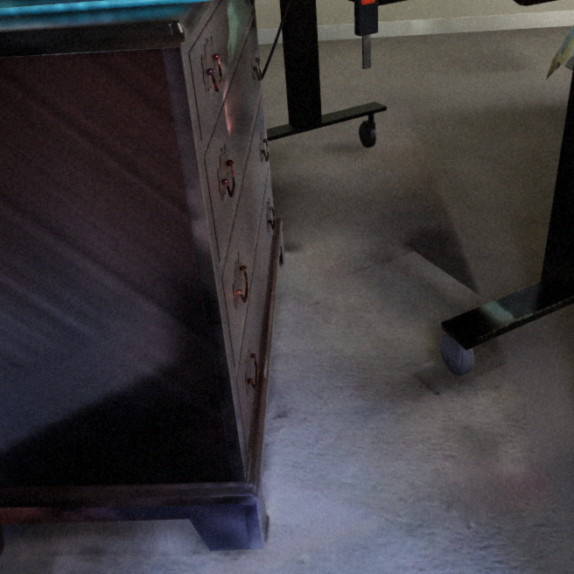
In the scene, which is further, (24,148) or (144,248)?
(144,248)

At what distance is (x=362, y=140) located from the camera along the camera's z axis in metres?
2.400

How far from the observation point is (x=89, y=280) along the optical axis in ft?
2.717

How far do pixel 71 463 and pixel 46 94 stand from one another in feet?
1.778

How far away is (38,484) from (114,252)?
430 mm

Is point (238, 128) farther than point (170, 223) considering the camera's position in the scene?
Yes

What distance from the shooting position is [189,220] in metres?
0.779

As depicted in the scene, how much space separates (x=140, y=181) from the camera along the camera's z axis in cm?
75.6

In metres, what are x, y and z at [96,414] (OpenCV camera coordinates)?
(-0.260, 0.174, 0.945)

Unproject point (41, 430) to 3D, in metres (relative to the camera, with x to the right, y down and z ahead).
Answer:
(-0.342, 0.199, 0.965)

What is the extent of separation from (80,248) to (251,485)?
43.5 cm

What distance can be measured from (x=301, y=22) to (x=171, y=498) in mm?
1498

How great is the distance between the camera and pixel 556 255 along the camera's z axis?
4.272ft

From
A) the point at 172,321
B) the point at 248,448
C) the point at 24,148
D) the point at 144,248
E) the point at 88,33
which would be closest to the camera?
the point at 88,33

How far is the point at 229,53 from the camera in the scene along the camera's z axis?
1018 millimetres

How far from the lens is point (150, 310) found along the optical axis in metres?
0.848

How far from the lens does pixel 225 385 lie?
0.909 m

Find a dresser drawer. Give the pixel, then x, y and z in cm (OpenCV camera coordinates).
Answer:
(234, 287), at (-7.3, 0.1, 96.6)
